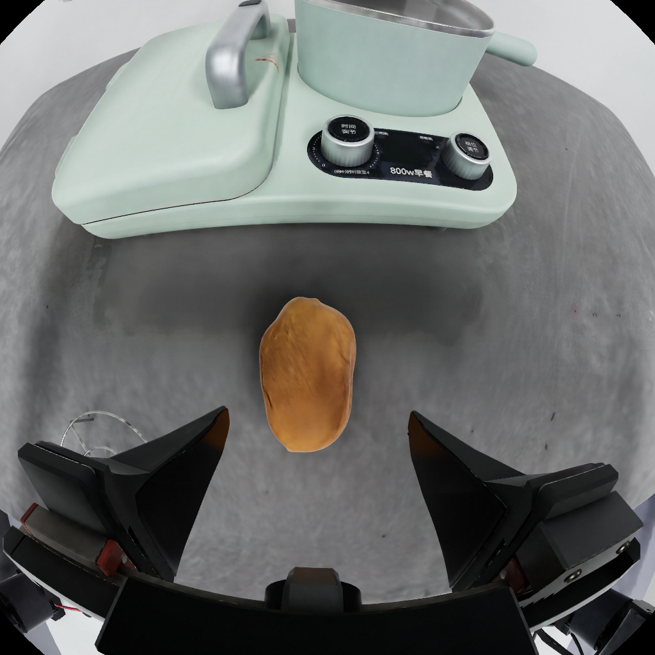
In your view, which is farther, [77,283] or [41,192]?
[41,192]

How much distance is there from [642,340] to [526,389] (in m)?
0.230

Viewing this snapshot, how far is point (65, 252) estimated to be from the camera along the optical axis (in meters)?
0.213

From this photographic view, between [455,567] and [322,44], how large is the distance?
28.4 cm

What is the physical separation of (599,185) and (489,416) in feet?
1.267

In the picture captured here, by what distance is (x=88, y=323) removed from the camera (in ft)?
0.659

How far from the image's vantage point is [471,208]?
17.1 cm

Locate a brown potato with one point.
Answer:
[298,363]

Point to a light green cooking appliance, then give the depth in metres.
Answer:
[181, 152], 0.132 metres

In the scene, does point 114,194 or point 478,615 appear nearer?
point 478,615

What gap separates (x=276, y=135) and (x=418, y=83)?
10.7 centimetres

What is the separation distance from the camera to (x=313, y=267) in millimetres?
217

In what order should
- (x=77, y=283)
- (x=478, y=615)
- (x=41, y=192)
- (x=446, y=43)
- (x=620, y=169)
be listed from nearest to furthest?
(x=478, y=615)
(x=446, y=43)
(x=77, y=283)
(x=41, y=192)
(x=620, y=169)

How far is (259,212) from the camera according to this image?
6.91 inches

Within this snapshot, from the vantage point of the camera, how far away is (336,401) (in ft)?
0.498

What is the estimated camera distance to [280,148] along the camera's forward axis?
0.566 ft

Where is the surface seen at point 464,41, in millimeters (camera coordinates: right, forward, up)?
(88, 113, 184)

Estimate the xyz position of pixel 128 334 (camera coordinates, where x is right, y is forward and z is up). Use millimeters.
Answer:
(-159, 201, -5)

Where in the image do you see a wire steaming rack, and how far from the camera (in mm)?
[112, 415], 157 mm

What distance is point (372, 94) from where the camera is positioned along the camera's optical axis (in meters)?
0.168
